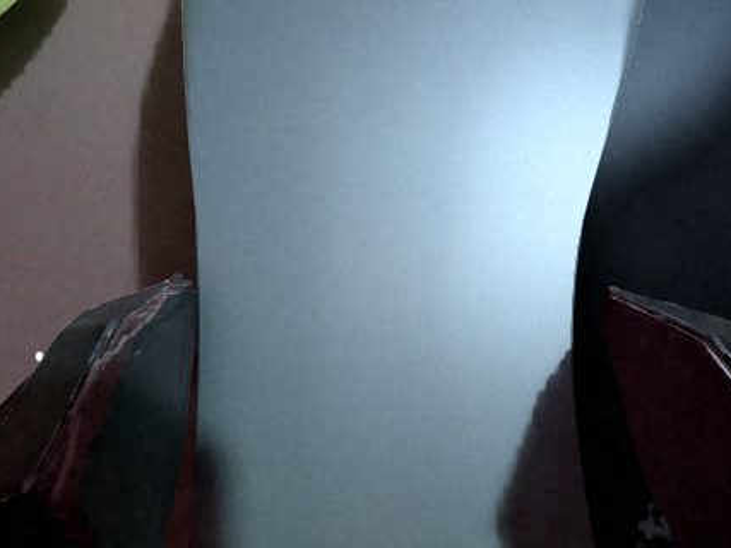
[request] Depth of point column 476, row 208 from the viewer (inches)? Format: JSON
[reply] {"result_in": 4.2}
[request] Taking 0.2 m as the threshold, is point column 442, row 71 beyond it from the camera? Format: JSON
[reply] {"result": false}
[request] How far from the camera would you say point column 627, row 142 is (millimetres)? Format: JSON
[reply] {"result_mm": 170}
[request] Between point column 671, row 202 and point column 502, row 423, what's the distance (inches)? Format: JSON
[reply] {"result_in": 4.0}
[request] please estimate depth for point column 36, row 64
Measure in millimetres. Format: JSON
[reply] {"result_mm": 168}
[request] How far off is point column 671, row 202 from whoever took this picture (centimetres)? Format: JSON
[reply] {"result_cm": 16.9}
